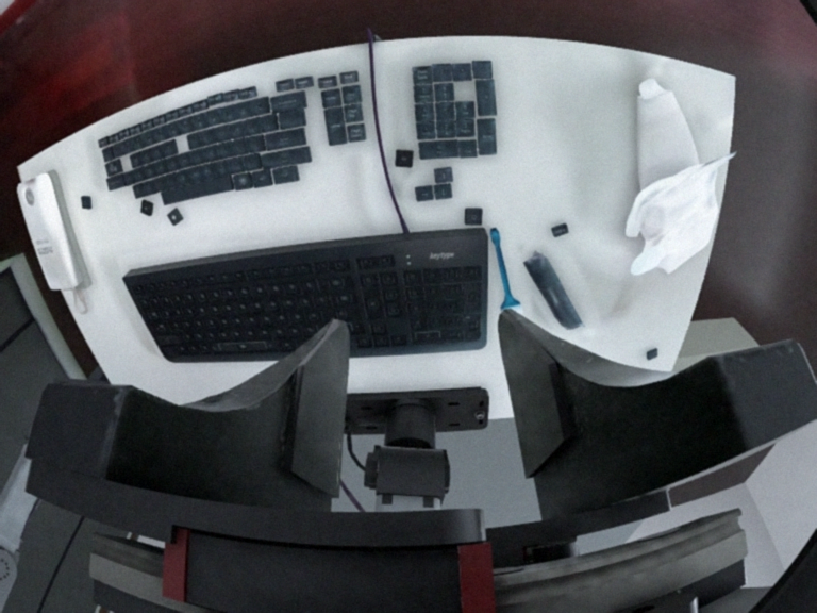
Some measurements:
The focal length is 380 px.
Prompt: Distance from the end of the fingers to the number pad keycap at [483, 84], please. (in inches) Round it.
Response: 9

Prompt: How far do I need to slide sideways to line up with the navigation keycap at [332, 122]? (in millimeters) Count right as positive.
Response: -62

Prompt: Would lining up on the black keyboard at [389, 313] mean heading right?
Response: No.

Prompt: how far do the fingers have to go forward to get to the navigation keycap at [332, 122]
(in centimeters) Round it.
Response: 22

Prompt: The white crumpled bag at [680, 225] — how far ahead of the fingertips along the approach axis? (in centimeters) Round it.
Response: 15

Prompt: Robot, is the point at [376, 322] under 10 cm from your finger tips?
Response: No.

